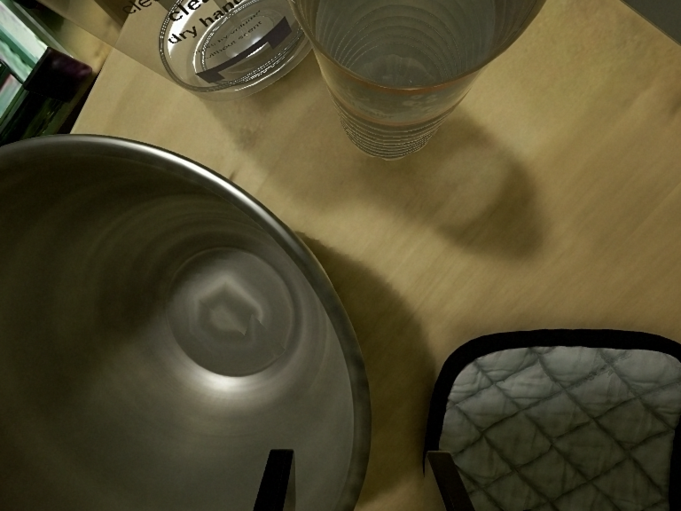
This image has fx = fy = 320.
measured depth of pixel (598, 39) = 193 mm
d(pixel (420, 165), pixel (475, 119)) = 44 mm
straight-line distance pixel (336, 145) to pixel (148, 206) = 125 mm
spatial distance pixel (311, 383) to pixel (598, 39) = 278 mm
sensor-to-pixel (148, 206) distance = 198 mm
